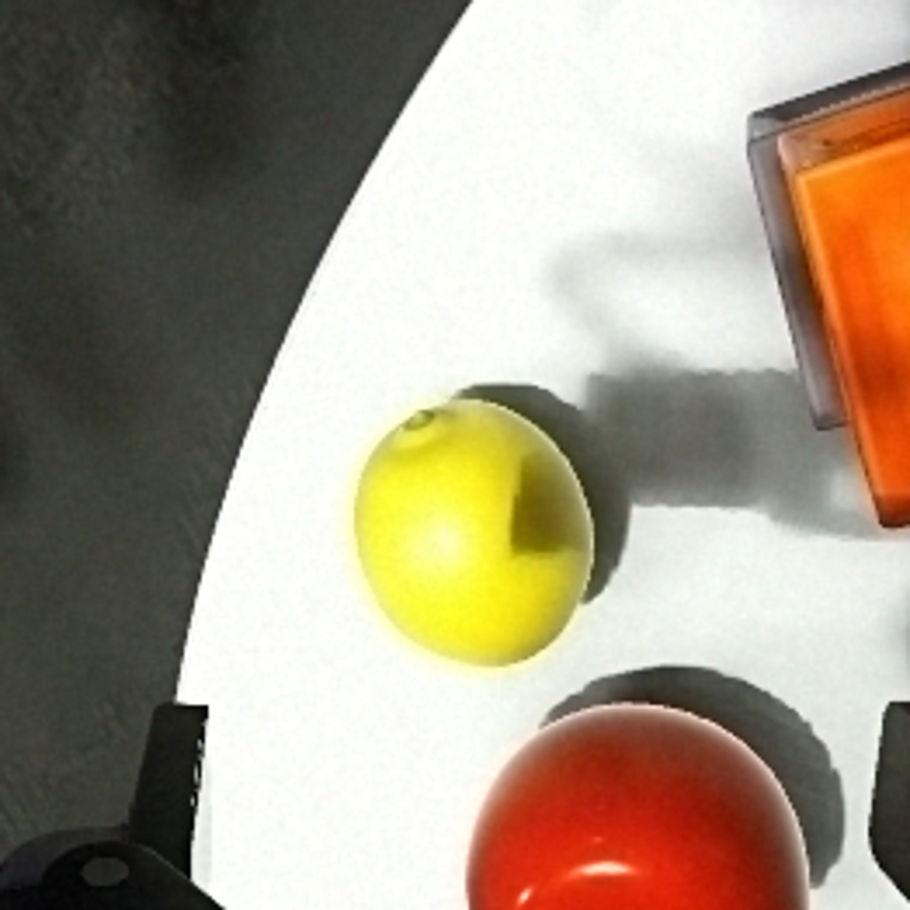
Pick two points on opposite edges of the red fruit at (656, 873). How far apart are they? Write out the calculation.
Actual span ≈ 7.2 cm
Endpoints: (466, 873), (808, 873)
Span in pixels = 808 - 466 = 342 px
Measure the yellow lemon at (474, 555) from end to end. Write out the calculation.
Actual span ≈ 5.9 cm
Endpoints: (474, 399), (474, 666)
Span in pixels = 666 - 399 = 267 px
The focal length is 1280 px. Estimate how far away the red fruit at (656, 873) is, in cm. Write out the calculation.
Distance = focal length * actual span / span in pixels = 1280 * 7.2 / 342 = 26.9 cm
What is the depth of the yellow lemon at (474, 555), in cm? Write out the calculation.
Distance = focal length * actual span / span in pixels = 1280 * 5.9 / 267 = 28.3 cm
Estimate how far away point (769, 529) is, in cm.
30.0
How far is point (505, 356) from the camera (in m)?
0.305
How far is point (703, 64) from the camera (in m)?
0.269
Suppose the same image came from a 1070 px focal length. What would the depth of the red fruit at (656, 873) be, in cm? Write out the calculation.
Distance = focal length * actual span / span in pixels = 1070 * 7.2 / 342 = 22.5 cm
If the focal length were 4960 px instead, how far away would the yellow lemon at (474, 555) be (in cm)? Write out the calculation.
Distance = focal length * actual span / span in pixels = 4960 * 5.9 / 267 = 109.6 cm
